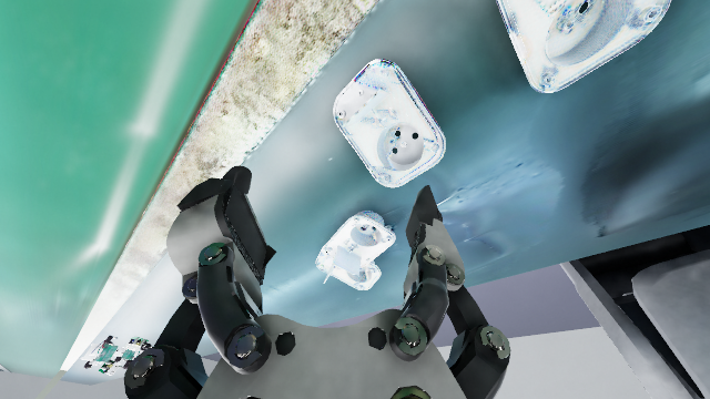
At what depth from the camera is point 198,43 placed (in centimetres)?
14.6

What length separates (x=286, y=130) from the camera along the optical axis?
0.591ft

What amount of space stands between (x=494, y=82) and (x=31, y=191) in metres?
0.513

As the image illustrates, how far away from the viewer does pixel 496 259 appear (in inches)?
10.77

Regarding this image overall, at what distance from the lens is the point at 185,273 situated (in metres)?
0.081

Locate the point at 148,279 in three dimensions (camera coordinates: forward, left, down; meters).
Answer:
(0.411, 0.395, 0.154)

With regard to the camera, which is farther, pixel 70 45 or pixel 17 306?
pixel 17 306

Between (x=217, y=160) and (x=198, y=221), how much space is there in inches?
6.04

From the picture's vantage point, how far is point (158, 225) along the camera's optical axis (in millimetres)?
283

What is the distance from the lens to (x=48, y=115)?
19.3 cm

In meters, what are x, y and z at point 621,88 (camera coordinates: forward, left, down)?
(0.140, -0.173, -0.072)

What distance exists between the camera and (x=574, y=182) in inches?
7.45

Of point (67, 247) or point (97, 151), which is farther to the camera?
point (67, 247)

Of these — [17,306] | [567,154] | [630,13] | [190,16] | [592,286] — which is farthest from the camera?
[17,306]

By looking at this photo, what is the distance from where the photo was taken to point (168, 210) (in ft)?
0.852

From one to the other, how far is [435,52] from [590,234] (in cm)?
25.6

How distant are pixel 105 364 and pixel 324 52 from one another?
163.2cm
